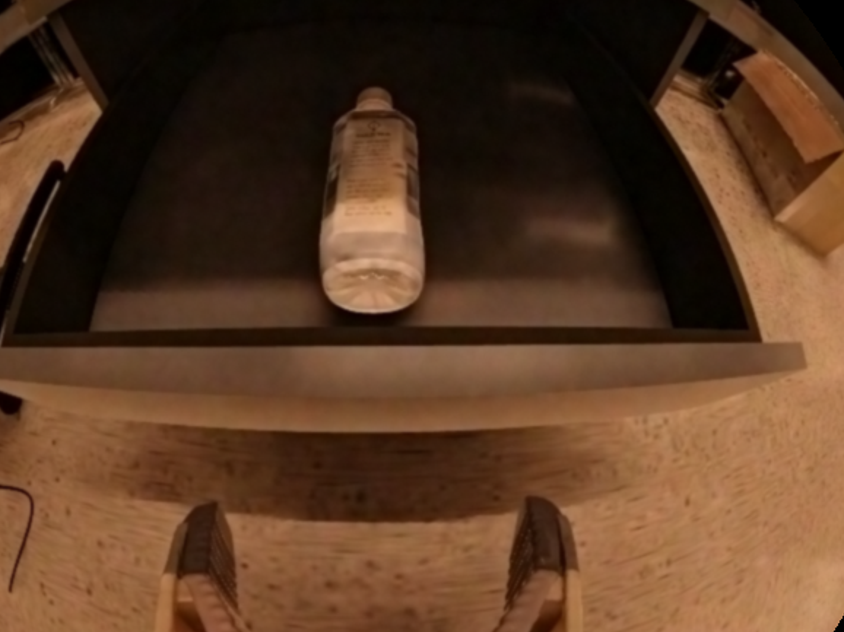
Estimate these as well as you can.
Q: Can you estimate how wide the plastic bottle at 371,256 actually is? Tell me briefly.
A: Something like 6 cm.
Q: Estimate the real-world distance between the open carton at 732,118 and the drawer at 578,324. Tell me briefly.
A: Estimated: 123 cm.
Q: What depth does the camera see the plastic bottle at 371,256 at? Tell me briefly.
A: Roughly 19 cm.
